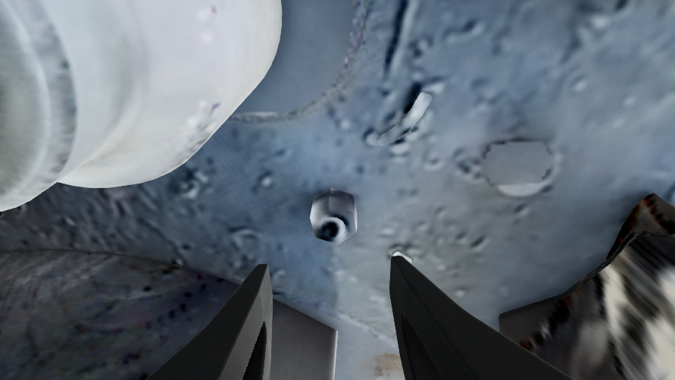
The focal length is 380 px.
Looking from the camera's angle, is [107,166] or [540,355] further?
[540,355]

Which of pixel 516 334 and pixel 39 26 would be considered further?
pixel 516 334

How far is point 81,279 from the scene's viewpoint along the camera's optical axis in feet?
0.48

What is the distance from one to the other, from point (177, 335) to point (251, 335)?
0.227 ft

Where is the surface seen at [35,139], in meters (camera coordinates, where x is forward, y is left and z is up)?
(0.048, 0.038, 0.007)

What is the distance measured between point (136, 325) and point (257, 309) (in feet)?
0.23

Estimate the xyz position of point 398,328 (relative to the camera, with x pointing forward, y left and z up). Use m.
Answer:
(0.105, -0.016, -0.036)

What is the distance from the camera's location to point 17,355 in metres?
0.12

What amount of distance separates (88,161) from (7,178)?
0.67 inches

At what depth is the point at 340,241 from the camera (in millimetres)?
134

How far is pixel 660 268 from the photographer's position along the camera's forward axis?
0.409ft

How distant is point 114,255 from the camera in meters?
0.16

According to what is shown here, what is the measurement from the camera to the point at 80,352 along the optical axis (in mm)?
122

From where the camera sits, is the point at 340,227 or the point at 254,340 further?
the point at 340,227

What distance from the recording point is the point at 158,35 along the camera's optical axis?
0.06m

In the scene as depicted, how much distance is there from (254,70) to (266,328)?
64 mm

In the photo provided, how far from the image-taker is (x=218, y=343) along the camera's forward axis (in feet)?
0.23
